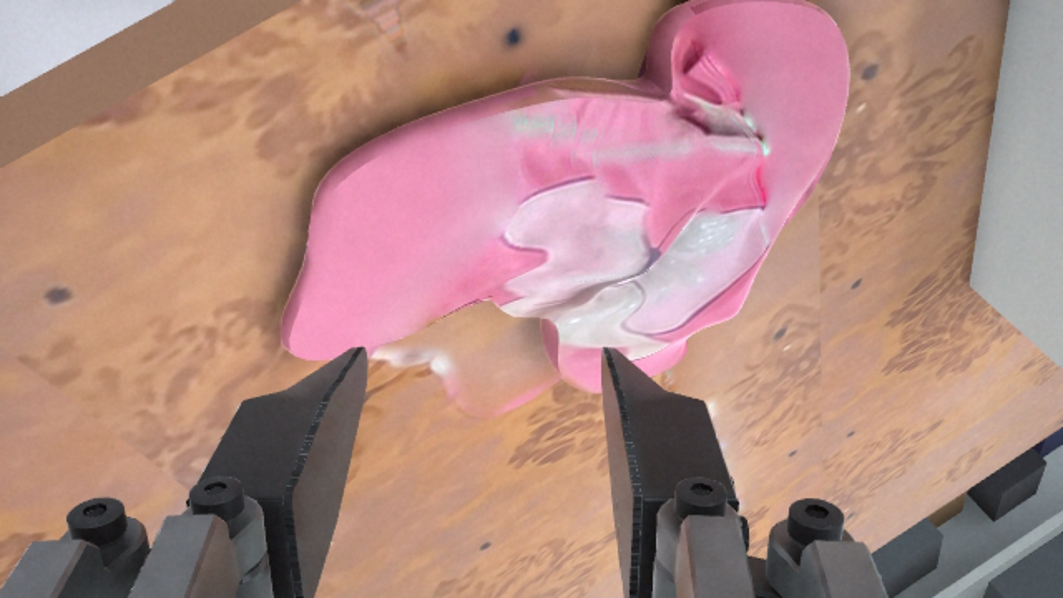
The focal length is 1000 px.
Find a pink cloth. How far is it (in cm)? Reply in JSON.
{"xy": [550, 165], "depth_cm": 35.6}
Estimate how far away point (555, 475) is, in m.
0.568
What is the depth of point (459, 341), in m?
0.440
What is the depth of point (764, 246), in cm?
44.2
